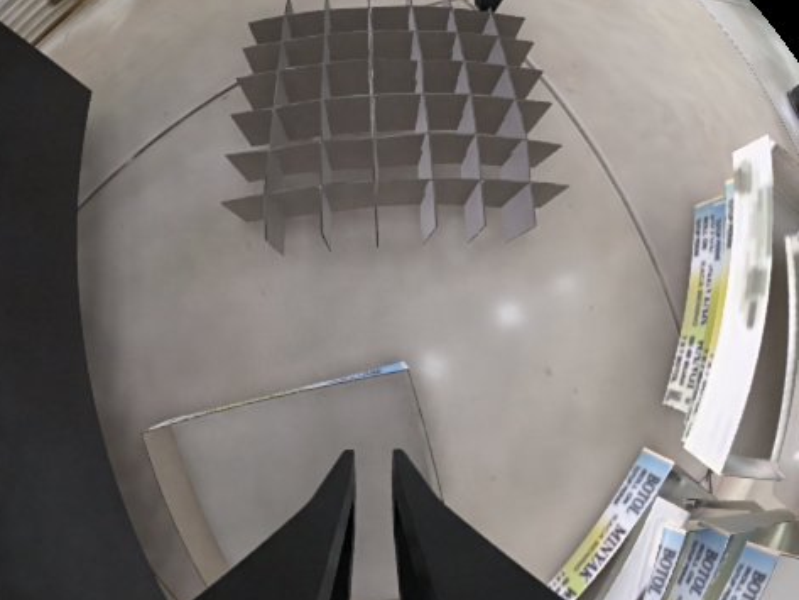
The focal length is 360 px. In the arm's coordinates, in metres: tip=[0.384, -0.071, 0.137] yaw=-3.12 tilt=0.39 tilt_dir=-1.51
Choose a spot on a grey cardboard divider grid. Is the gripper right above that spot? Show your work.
Grey cardboard divider grid: at (441, 53)
Going straight down, the gripper lands at: (375, 411)
Offset right in the image ≈ 0.036 m
Offset up in the image ≈ 0.173 m
Image right, in the arm's axes = (cos(yaw), sin(yaw)) = (cos(-3.12), sin(-3.12)) = (-1.000, -0.022)
Image up, in the arm's axes = (-sin(yaw), cos(yaw)) = (0.022, -1.000)
Move = offset right × image right + offset up × image up = 0.036 × (-1.000, -0.022) + 0.173 × (0.022, -1.000) = (-0.032, -0.174) m
Target = tip + move = (0.384, -0.071) + (-0.032, -0.174) = (0.352, -0.245) m
Length of the move = √((-0.032)² + (-0.174)²) = 0.177 m
Lined up (within 0.02 m)? 0.177 ≥ 0.02, so no
